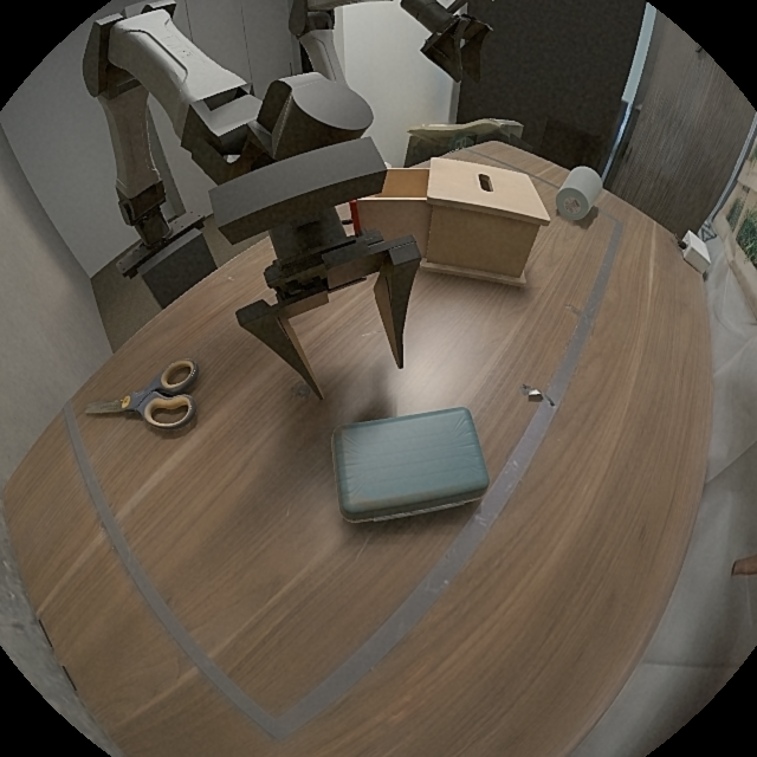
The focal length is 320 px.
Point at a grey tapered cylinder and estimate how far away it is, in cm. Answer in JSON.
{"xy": [581, 194], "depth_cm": 45.9}
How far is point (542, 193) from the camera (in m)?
0.575
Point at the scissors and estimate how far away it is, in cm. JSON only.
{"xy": [134, 402], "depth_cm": 29.2}
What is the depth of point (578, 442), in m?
0.284
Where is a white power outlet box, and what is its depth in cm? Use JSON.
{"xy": [696, 245], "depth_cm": 46.9}
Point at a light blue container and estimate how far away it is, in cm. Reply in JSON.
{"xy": [369, 480], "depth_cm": 22.4}
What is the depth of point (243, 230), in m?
0.144
